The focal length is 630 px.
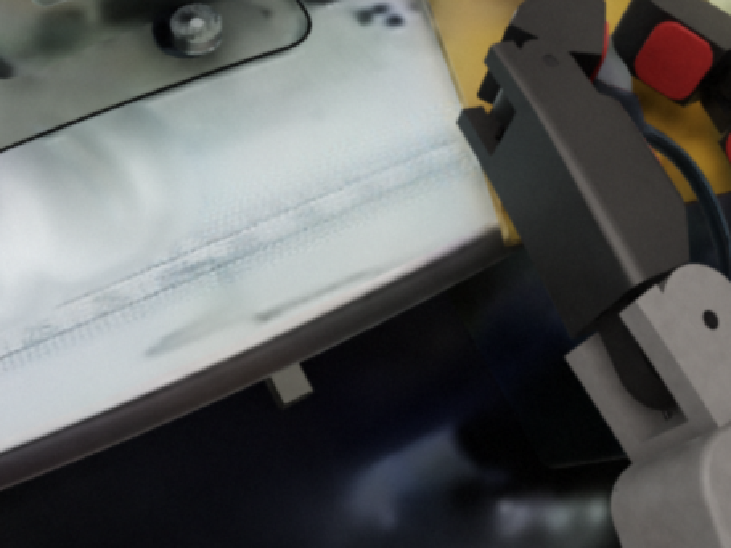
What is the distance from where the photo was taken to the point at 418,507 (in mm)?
939

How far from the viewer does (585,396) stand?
82.8cm

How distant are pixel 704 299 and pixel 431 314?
0.893 metres

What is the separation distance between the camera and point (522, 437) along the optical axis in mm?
1017

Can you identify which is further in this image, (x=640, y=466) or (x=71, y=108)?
(x=71, y=108)

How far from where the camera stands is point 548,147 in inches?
7.07

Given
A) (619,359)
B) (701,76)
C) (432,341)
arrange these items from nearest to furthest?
(619,359)
(701,76)
(432,341)

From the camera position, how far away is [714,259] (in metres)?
0.848

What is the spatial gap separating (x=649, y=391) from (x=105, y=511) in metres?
0.856

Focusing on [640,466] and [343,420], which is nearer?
[640,466]

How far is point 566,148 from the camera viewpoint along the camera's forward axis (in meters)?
0.175

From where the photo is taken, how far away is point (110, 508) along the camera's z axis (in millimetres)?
826

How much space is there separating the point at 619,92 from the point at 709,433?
15.6 centimetres

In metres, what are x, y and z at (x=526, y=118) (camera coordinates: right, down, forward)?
(0.050, -0.047, 0.186)

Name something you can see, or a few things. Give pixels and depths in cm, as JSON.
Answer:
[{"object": "small round metal knob", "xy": [195, 31], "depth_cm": 22.8}]

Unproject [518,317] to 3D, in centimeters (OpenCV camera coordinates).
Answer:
(22.2, 6.5, 90.1)

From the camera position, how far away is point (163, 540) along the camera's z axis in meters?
0.831

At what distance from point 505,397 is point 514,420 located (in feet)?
0.137
